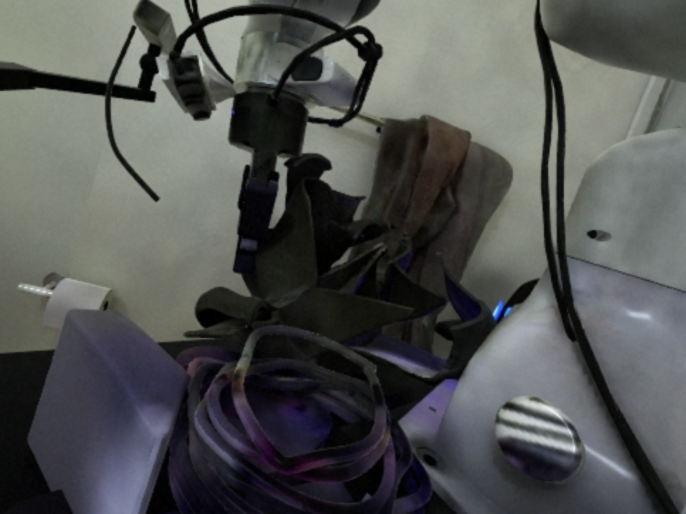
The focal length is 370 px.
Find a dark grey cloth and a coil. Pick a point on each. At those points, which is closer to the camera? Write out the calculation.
Dark grey cloth: at (311, 287), depth ≈ 34.2 cm
Coil: at (188, 487), depth ≈ 15.1 cm
Compare the depths: 15.1 < 34.2
Answer: coil
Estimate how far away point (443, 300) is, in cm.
33.1
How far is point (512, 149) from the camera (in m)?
1.041
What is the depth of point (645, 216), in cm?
22.2
